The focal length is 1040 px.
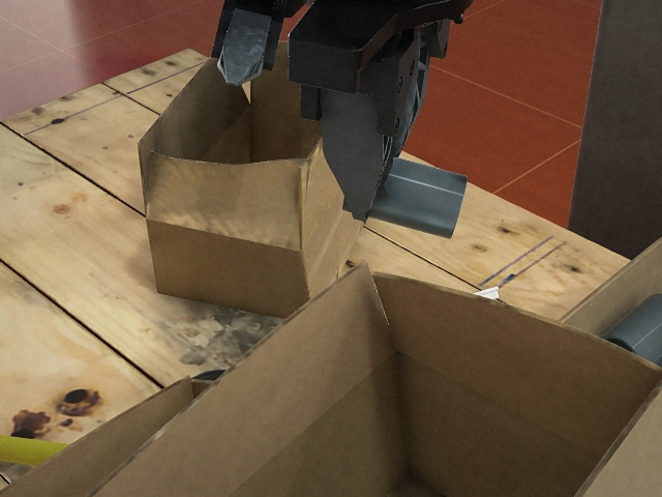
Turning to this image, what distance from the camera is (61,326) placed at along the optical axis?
2.334 ft

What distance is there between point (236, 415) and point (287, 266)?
34.8 centimetres

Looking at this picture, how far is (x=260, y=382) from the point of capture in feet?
1.13

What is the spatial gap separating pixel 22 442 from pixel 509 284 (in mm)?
352

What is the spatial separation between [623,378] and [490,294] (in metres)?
0.38

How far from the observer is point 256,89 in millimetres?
828

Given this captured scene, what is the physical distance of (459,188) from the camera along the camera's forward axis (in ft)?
1.43

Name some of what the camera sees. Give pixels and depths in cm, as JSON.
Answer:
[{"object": "grey coupler", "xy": [431, 199], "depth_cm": 43.4}]

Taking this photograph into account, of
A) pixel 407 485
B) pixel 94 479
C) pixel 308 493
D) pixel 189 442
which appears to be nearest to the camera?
pixel 189 442

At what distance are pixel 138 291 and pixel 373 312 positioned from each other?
1.278ft

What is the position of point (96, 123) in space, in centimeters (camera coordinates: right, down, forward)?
(-21.1, -11.2, 94.2)

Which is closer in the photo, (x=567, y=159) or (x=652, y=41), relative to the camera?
(x=652, y=41)

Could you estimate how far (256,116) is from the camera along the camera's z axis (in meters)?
0.84

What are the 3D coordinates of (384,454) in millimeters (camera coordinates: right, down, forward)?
(21, 82, 417)

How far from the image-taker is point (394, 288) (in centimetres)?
36.9

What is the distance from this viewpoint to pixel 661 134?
831 mm

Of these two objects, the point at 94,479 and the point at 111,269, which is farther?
the point at 111,269

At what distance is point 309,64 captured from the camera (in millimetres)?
344
